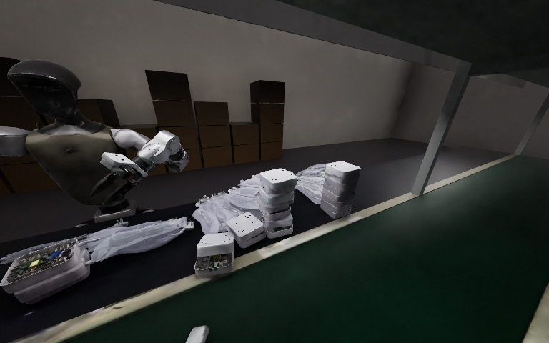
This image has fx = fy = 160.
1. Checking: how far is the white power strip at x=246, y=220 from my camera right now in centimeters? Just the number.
58
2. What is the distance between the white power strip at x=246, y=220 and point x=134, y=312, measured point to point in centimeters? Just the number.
33
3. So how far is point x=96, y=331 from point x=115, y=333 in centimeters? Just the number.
4
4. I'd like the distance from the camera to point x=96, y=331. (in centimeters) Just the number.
34
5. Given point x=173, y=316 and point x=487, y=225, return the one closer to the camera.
point x=173, y=316
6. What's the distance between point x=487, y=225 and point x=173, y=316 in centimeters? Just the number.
113
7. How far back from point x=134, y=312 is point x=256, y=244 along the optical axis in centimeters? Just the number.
19
